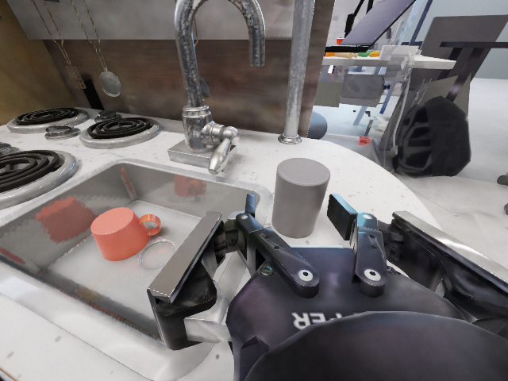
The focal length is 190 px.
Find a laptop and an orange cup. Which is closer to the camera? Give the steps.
Laptop: pixel (383, 15), depth ≈ 69.0 cm
Orange cup: pixel (113, 241), depth ≈ 21.6 cm
Depths: 21.6 < 69.0
Closer to the camera: orange cup
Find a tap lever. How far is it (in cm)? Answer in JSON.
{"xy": [223, 135], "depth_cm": 25.0}
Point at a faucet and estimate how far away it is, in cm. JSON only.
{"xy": [191, 73], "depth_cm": 22.0}
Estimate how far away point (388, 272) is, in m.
0.080
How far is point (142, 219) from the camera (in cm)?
24.0
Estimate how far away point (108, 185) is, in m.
0.274
